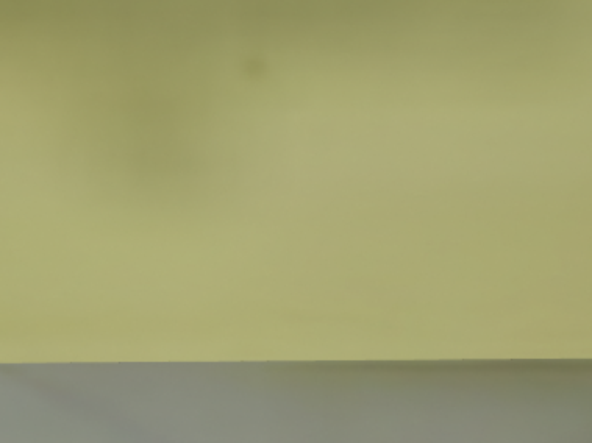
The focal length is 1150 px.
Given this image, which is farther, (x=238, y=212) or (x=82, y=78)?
(x=238, y=212)

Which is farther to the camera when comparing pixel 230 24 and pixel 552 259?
pixel 552 259

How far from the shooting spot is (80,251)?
255 millimetres

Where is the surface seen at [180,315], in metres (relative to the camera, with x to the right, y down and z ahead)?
(-0.027, 0.022, 0.270)

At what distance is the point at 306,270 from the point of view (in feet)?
0.852

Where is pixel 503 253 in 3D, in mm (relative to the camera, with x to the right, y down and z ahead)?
(46, 7, 256)

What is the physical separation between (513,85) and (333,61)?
1.39 inches

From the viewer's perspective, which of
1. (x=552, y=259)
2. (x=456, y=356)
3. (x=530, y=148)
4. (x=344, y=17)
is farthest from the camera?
(x=456, y=356)

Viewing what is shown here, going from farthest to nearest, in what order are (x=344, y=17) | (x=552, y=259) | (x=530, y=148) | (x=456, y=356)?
(x=456, y=356)
(x=552, y=259)
(x=530, y=148)
(x=344, y=17)

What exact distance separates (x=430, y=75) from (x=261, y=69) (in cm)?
3.2

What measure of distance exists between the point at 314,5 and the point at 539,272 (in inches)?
3.42

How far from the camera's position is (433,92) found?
22.6 centimetres

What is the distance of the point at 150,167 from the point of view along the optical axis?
239 mm

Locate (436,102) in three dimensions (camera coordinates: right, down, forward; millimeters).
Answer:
(28, -23, 228)

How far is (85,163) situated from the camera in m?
0.238

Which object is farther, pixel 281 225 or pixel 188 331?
pixel 188 331

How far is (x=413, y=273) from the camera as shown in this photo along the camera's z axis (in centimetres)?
26.1

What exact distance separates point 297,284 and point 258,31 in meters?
0.069

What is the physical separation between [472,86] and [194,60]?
54 millimetres

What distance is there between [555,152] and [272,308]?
2.93 inches

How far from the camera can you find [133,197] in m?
0.244

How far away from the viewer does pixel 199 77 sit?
8.79 inches

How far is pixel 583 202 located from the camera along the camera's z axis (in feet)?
0.807
